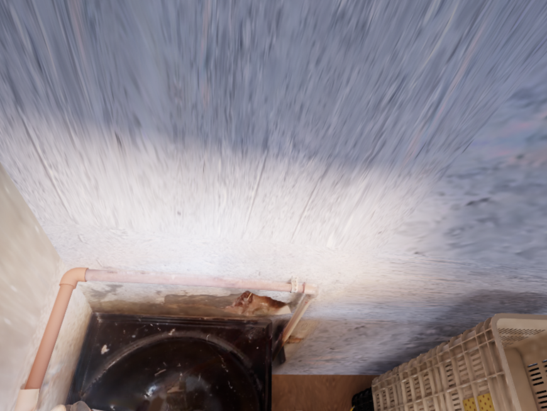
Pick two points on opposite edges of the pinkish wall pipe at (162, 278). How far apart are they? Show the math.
True size ≈ 46.5 cm
Edge pixels: (85, 274), (293, 286)
Size in pixels = sqrt((293 - 85)^2 + (286 - 274)^2) = 208 px
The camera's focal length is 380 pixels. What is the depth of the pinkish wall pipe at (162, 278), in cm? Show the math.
Depth = focal length * true size / size in pixels = 380 * 46.5 / 208 = 85.0 cm
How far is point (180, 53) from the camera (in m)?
0.431
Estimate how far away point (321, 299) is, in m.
1.088
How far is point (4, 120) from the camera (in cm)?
49.8
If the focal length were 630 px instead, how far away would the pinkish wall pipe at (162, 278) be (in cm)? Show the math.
Depth = focal length * true size / size in pixels = 630 * 46.5 / 208 = 140.8 cm
